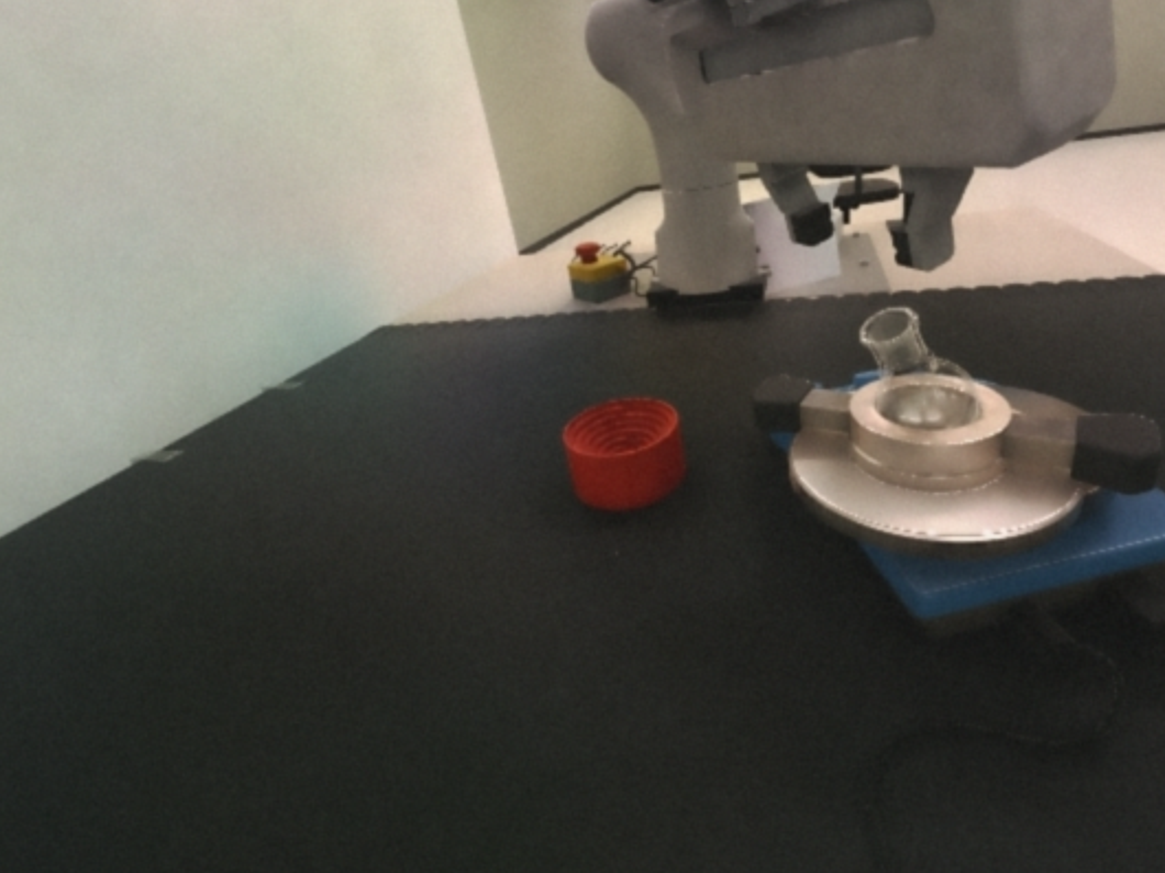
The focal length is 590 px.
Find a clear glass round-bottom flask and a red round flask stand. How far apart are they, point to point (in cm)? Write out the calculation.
Clear glass round-bottom flask: pixel (897, 341), depth ≈ 26.6 cm
Red round flask stand: pixel (616, 465), depth ≈ 44.6 cm
Offset in the image plane ≈ 16.3 cm
Depth offset = 44.6 - 26.6 = 18.0 cm
Straight-line distance = √(offset in the image plane² + depth offset²) = √(16.3² + 18.0²) = 24.3 cm
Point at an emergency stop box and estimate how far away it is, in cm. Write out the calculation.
Pixel: (601, 284)
Opposite edges: (592, 242), (604, 303)
Span in the image = √((604 - 592)² + (303 - 242)²) = 62 px
True span ≈ 10.2 cm
Depth = focal length · true span / span in the image = 590 · 10.2 / 62 = 97.1 cm
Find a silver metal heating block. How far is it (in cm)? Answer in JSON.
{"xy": [886, 476], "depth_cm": 29.4}
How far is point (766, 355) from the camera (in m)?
0.70
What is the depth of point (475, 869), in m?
0.25
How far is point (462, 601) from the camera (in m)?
0.40
